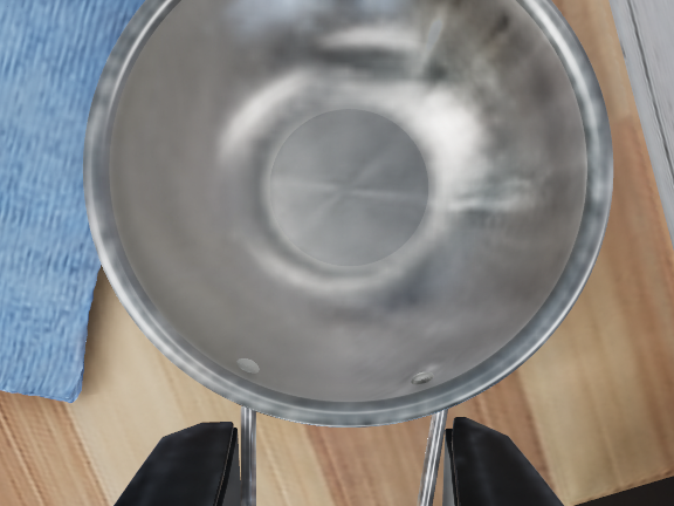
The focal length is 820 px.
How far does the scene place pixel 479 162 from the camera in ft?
0.584

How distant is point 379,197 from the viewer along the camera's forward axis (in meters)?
0.181

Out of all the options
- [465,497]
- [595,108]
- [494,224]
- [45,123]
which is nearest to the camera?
[465,497]

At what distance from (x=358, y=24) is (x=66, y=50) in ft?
0.237

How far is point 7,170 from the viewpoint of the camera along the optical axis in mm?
203

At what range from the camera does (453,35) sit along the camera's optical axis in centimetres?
17.2

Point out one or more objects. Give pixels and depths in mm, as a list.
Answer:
- silver metal pan [279, 168]: 182 mm

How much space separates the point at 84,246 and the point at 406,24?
0.097 metres

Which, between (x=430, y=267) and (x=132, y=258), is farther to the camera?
(x=430, y=267)

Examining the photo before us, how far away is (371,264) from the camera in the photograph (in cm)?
18.0

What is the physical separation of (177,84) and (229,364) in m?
0.059

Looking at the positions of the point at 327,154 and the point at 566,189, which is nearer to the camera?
the point at 566,189

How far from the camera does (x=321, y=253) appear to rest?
0.591ft

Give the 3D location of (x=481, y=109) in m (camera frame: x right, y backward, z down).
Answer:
(0.031, -0.176, -0.031)

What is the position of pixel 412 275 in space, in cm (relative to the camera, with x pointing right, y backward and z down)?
(1.6, -17.8, 0.5)

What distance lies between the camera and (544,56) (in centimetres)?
15.9

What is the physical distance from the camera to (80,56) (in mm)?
197
